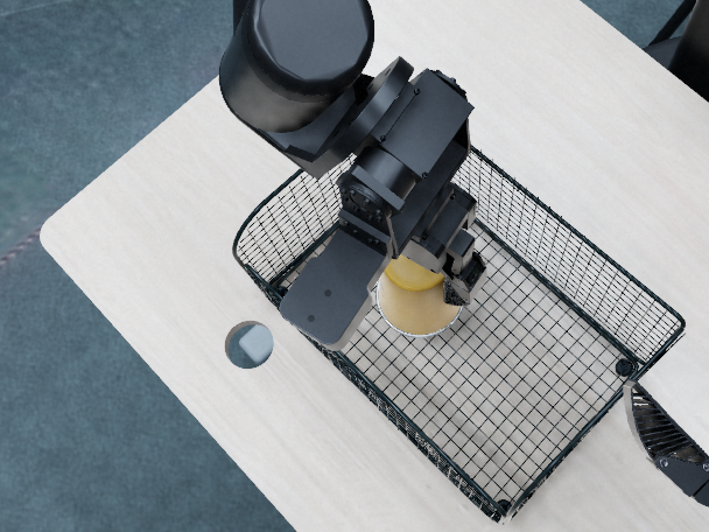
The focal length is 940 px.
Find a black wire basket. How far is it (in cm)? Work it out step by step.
Pixel: (506, 509)
Endpoints: (401, 430), (581, 233)
Apparent size = √((581 − 401)² + (430 − 233)²) = 267 px
Real size ≈ 22.8 cm
Depth = focal length × real size / apparent size = 940 × 22.8 / 267 = 80.3 cm
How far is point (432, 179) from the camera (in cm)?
64.9
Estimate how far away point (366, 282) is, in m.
0.617
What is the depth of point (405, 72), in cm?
56.3
